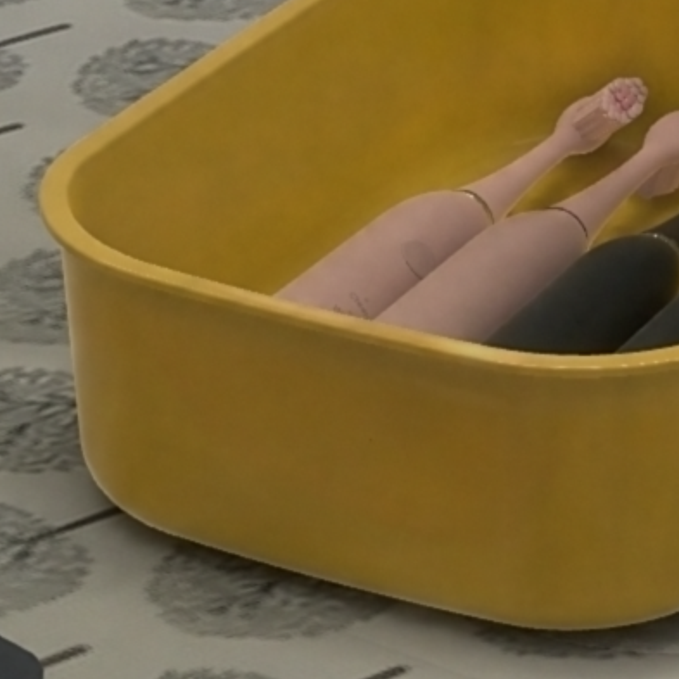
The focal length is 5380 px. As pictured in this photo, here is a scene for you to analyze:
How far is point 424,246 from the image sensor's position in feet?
3.812

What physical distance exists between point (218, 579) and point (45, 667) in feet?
0.161

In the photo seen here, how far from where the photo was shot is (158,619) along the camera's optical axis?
1.062 m

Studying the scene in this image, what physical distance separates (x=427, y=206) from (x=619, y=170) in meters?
0.058

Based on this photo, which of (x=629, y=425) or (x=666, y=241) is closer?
(x=629, y=425)

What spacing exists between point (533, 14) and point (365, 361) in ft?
0.757

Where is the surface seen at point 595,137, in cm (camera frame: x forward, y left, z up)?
(124.1, -5.9, 4.7)

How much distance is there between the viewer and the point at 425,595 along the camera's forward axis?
105.7 cm

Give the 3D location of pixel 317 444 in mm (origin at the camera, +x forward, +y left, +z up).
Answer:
(1051, 4, -21)

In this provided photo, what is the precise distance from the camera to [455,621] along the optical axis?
3.486 ft

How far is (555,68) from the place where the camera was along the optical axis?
1.255 meters

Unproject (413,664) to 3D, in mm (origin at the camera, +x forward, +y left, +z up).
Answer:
(1047, -14, -63)

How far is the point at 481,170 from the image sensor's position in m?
1.249

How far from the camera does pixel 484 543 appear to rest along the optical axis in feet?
3.423

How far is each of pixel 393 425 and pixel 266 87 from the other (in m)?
0.147

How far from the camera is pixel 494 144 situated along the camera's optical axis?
1.254 metres

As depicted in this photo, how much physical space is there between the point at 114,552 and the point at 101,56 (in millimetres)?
259

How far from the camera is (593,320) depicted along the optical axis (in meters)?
1.129
